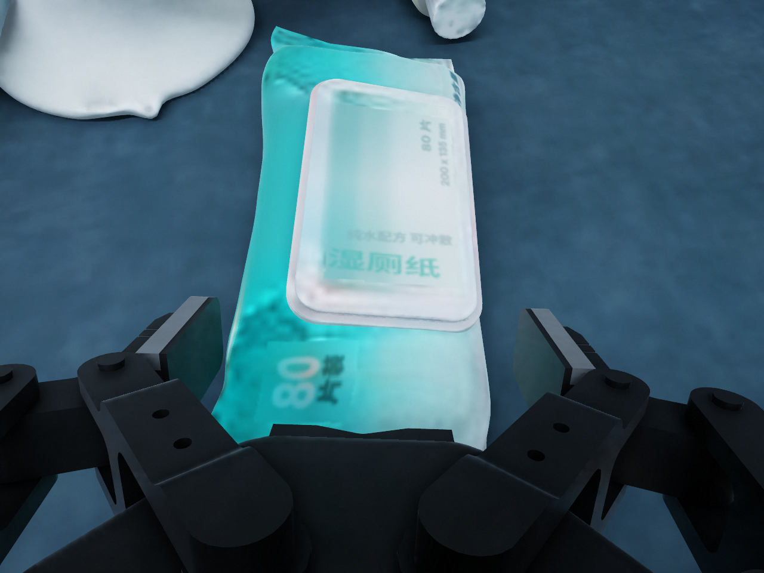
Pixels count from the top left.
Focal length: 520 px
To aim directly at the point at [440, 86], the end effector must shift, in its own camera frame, up.
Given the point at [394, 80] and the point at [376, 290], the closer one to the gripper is the point at [376, 290].
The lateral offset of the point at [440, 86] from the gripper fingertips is 2.8 cm right.
